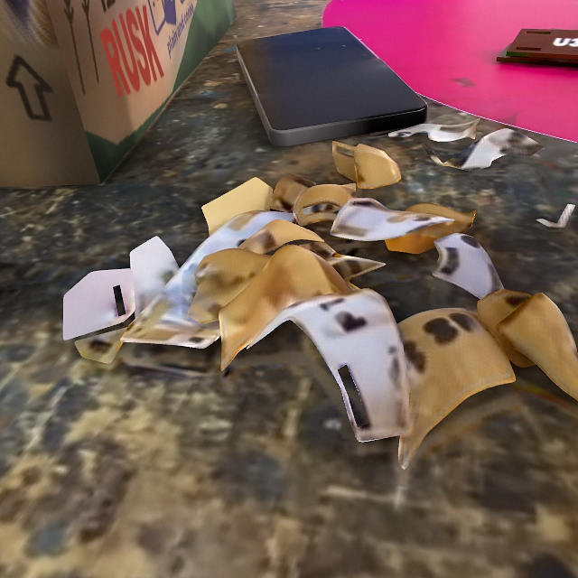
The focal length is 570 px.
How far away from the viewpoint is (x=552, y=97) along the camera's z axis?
0.297 m

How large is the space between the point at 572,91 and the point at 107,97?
0.238 m

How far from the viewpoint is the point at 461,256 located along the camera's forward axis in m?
0.175

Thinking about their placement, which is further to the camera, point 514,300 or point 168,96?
point 168,96

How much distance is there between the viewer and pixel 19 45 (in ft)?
0.735

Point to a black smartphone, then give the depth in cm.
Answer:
(321, 86), 31.3 cm

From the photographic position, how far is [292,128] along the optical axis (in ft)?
0.890

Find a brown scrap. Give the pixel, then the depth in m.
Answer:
(290, 272), 0.162 m

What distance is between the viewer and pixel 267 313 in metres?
0.163

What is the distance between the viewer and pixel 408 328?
0.495 ft

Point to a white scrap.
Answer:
(458, 259)

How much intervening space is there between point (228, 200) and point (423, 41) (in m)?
0.243

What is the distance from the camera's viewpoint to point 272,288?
0.164 m

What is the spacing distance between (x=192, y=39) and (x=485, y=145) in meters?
0.228

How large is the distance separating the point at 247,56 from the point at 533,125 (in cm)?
18.9

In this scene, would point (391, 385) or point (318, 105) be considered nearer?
point (391, 385)

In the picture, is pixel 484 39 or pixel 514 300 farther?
pixel 484 39

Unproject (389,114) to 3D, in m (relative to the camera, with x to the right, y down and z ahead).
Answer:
(0.049, -0.084, 0.275)

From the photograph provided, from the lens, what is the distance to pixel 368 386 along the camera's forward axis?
14.2 cm

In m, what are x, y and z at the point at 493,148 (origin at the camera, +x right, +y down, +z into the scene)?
(0.086, -0.059, 0.240)
